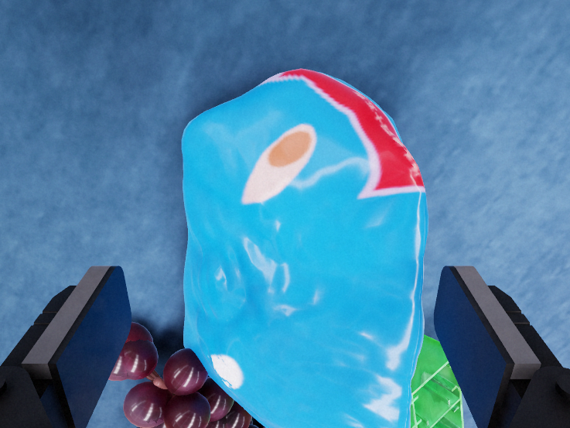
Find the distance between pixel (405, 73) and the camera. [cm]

around 17.5 cm

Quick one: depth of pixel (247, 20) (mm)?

around 165 mm

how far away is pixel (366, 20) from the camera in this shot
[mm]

around 166 mm

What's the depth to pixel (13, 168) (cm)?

around 18.9 cm

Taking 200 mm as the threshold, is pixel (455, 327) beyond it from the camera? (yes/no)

no

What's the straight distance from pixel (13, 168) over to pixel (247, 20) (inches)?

around 4.6 in

